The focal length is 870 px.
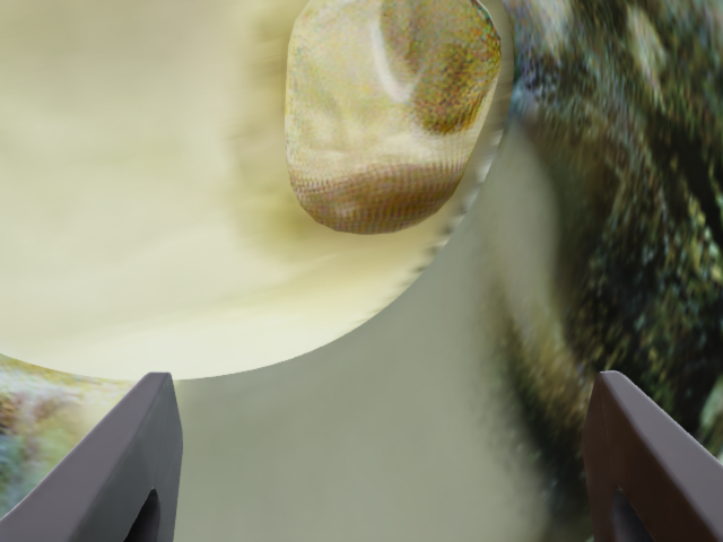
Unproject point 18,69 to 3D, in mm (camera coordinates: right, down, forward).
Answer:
(-85, -50, 216)

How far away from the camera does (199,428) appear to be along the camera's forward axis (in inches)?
10.17

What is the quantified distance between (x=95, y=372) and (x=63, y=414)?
0.016m

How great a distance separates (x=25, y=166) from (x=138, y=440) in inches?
6.05

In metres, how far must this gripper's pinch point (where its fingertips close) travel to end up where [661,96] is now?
0.087

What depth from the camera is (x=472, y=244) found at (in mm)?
244

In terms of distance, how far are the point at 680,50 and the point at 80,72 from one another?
0.143 metres

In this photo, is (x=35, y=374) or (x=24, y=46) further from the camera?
(x=35, y=374)

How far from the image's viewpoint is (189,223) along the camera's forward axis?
0.243 m

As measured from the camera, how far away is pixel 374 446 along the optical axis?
9.14 inches

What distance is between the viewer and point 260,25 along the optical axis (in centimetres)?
21.9

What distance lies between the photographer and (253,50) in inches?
8.72

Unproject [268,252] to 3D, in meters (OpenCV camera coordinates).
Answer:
(-0.027, -0.005, 0.251)

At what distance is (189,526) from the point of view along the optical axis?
230 millimetres

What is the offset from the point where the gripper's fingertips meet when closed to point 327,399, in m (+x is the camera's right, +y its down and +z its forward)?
(-0.013, 0.020, 0.137)

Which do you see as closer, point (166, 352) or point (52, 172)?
point (52, 172)

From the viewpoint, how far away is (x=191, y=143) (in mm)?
232

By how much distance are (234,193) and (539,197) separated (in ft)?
0.272

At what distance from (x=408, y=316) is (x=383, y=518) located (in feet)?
0.208

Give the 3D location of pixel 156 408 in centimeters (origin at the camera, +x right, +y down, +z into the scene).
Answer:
(-2.5, 1.7, 10.5)

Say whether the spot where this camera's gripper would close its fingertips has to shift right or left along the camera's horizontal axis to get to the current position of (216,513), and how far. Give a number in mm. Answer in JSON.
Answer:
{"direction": "left", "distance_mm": 42}

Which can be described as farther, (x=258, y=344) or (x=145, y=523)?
(x=258, y=344)

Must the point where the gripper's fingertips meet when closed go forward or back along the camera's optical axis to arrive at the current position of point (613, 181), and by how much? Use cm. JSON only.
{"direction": "forward", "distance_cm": 7.0}

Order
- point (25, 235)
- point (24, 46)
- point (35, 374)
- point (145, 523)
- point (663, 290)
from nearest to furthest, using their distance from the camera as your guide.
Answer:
point (145, 523) → point (663, 290) → point (24, 46) → point (25, 235) → point (35, 374)

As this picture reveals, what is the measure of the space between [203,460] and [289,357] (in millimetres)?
42

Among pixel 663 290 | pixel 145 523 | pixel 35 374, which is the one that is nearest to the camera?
pixel 145 523

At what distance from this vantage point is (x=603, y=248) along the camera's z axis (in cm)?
18.9
